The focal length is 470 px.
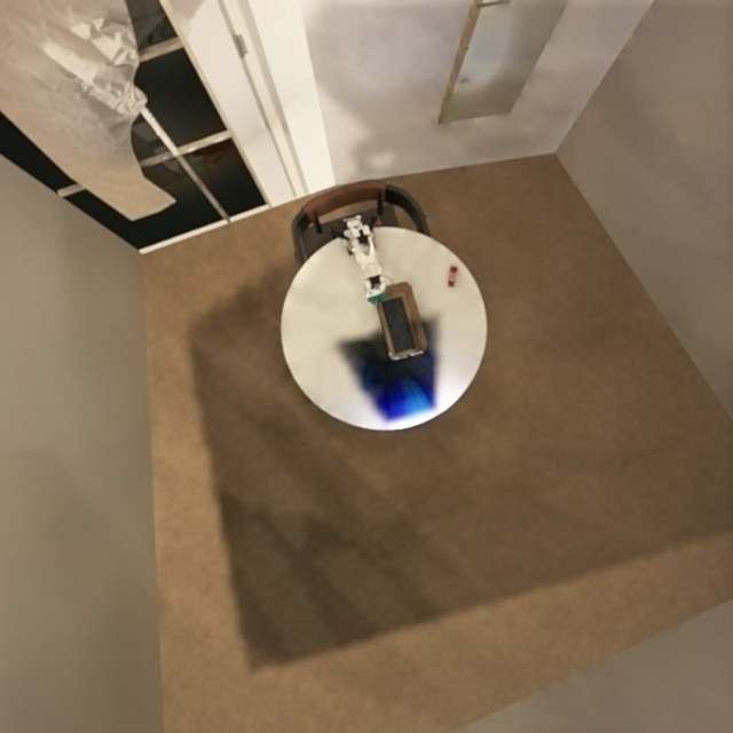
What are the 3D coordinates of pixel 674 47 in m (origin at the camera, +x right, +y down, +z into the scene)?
(1.053, -1.092, 1.624)

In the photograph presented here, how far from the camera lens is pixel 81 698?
5.628ft

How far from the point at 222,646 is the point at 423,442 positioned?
138.3 centimetres

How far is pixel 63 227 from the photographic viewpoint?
1880 mm

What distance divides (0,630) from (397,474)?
1.583m

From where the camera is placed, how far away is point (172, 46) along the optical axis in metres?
1.421

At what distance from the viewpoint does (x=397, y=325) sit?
1.689 m

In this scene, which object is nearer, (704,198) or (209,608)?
(704,198)

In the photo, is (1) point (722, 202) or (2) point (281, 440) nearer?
(1) point (722, 202)

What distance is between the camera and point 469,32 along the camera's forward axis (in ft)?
5.204

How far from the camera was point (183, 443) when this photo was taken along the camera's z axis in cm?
240.9

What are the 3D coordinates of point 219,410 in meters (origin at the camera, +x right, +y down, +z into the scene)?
(-0.751, 0.225, 2.422)

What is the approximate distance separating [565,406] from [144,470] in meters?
2.103

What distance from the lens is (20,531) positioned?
1.507 metres

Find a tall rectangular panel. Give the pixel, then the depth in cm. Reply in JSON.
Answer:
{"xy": [511, 36], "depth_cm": 163.2}

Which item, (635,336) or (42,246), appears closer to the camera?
(42,246)

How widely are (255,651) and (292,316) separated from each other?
167.7cm

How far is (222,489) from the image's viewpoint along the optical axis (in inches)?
93.60

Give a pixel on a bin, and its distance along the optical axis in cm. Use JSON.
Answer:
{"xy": [400, 329], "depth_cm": 168.8}
